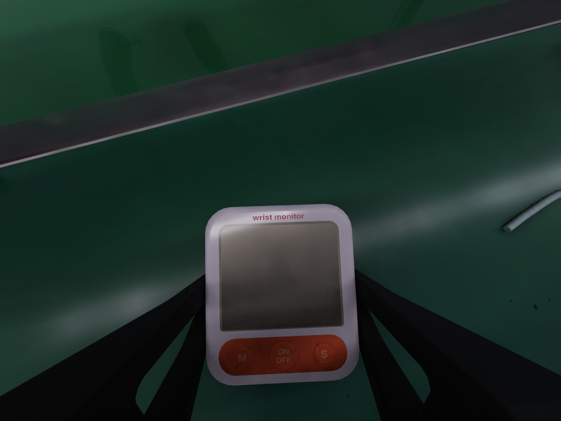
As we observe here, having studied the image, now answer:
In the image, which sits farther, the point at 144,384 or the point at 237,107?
the point at 237,107

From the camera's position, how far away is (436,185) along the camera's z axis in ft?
0.56

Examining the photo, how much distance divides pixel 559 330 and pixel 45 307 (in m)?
0.39

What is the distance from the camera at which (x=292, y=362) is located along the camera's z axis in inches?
3.48

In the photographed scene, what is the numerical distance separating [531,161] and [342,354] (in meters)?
0.24

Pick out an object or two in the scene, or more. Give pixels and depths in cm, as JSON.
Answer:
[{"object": "grey tube", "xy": [523, 218], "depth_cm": 16.1}]

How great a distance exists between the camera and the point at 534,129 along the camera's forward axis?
183mm

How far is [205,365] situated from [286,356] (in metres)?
0.09

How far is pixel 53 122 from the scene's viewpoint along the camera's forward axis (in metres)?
0.18

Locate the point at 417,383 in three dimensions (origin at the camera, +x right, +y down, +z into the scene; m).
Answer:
(0.097, 0.123, 0.143)

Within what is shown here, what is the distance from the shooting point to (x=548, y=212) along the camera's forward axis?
167 millimetres

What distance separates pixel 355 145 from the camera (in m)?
0.18

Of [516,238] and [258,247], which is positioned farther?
[516,238]

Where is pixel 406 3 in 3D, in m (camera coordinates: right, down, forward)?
(0.139, -0.229, 0.223)

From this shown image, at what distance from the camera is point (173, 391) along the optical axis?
3.02 inches

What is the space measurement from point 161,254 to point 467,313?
9.44 inches

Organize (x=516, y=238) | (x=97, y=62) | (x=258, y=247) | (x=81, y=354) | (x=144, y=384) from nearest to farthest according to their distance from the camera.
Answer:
(x=81, y=354) → (x=258, y=247) → (x=144, y=384) → (x=516, y=238) → (x=97, y=62)

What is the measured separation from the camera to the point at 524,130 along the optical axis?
0.18 meters
